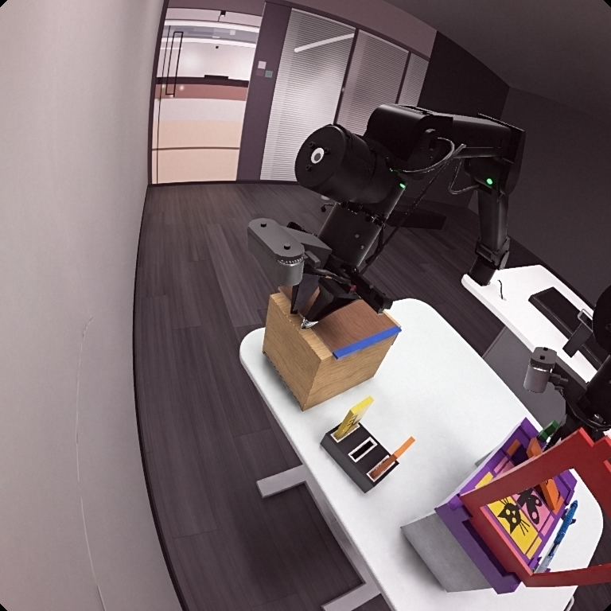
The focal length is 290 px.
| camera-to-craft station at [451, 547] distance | 20.7 cm |
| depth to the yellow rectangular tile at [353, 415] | 30.4 cm |
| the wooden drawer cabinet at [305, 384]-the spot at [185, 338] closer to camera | the wooden drawer cabinet at [305, 384] |
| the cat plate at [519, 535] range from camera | 17.5 cm |
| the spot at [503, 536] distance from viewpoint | 15.2 cm |
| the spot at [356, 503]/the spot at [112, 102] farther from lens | the spot at [112, 102] |
